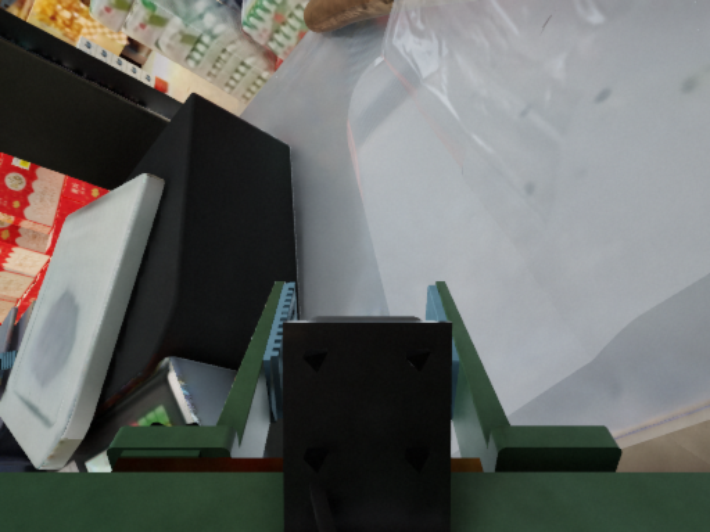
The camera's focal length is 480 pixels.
Input: Depth reading at the pale weighing pan near (50, 426)?
(A) 74.6 centimeters (B) 45.1 centimeters
Output: (B)
Input: what's the real distance the pale weighing pan near (50, 426) to the surface at (309, 406)
(A) 86.9 centimeters (B) 156.8 centimeters (C) 48.2 centimeters
Output: (C)
Input: How far apart are the surface at (269, 446) and the surface at (197, 311) in real space, point to point?
(A) 13.0 centimeters (B) 21.8 centimeters
Output: (A)
Input: Which sits in front relative to the camera, the surface at (309, 406) or the surface at (197, 311)?
(A) the surface at (309, 406) (B) the surface at (197, 311)
Output: (A)
Input: I'd like to know the distance between the surface at (257, 265) and the surface at (182, 513).
(A) 58.9 centimeters (B) 38.9 centimeters (C) 89.0 centimeters (D) 25.7 centimeters
Output: (B)
Input: Tell me the distance between the surface at (307, 449) and the surface at (280, 388).
(A) 3.3 centimeters (B) 14.4 centimeters (C) 1.6 centimeters (D) 6.9 centimeters
Output: (D)
Input: By what amount is the surface at (269, 446) deeper than the surface at (182, 513)?
(A) 53.5 centimeters (B) 32.7 centimeters
Output: (B)
Input: The surface at (280, 388) is how far from the camera?
(A) 5.5 centimeters (B) 23.4 centimeters (C) 14.4 centimeters (D) 8.9 centimeters
Output: (C)
